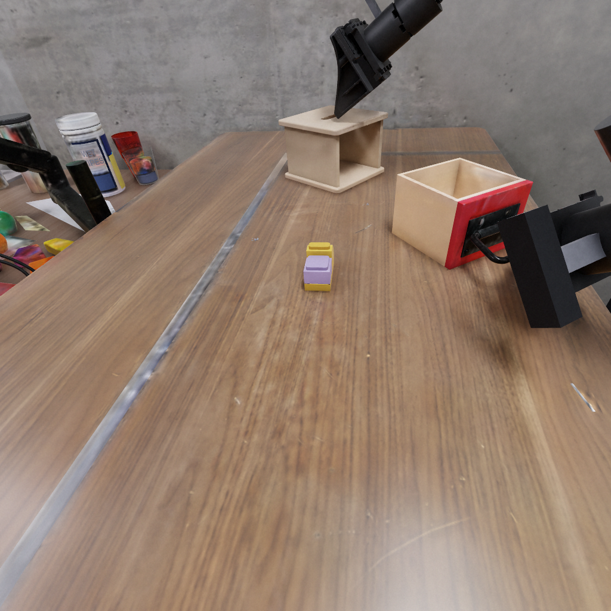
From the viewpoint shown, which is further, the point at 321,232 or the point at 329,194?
the point at 329,194

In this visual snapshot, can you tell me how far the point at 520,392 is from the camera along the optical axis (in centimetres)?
32.0

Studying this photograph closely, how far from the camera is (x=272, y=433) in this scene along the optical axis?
30.4 centimetres

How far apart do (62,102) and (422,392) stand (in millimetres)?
1428

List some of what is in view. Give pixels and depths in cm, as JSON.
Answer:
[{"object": "wipes canister", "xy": [83, 146], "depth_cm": 98.5}, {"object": "purple toy brick", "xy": [323, 264], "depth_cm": 43.7}, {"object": "clear cup", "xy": [136, 158], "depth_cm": 107.2}, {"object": "wooden box", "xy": [313, 159], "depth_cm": 69.2}]

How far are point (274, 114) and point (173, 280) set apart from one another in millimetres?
778

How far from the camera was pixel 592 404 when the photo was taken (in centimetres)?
30.6

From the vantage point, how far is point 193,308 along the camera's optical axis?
44.2cm

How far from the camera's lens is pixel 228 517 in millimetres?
256

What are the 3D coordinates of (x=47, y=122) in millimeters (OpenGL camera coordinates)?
(-865, 615, -1228)

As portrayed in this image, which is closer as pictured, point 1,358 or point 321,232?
point 1,358

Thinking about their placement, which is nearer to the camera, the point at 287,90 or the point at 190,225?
the point at 190,225

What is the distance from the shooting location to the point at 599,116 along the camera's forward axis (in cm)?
90.8

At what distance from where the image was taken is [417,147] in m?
0.88

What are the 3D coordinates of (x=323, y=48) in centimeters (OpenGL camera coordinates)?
(4.5, 66.1, -94.3)

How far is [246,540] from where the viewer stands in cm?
24.4

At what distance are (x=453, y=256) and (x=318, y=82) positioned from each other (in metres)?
0.78

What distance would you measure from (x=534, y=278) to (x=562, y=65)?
2.982ft
